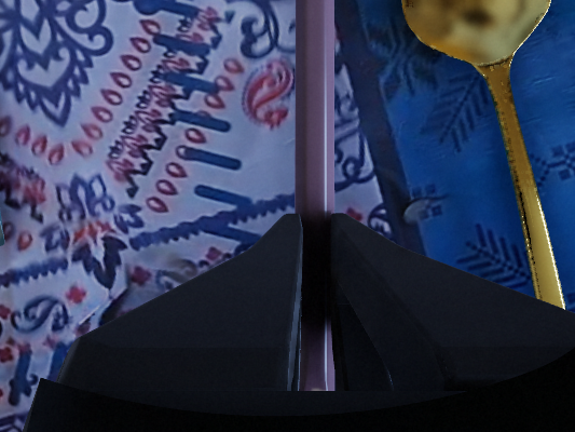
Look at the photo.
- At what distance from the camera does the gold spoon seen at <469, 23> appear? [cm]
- 18.2 cm.
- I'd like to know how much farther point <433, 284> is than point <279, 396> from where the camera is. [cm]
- 2.5 cm.
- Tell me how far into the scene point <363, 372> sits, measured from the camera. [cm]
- 11.5 cm.
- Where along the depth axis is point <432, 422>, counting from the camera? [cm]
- 1.7 cm.
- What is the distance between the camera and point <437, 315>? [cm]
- 6.7 cm.
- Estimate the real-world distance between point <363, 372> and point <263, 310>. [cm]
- 5.1 cm.
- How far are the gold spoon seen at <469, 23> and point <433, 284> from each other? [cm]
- 12.2 cm.
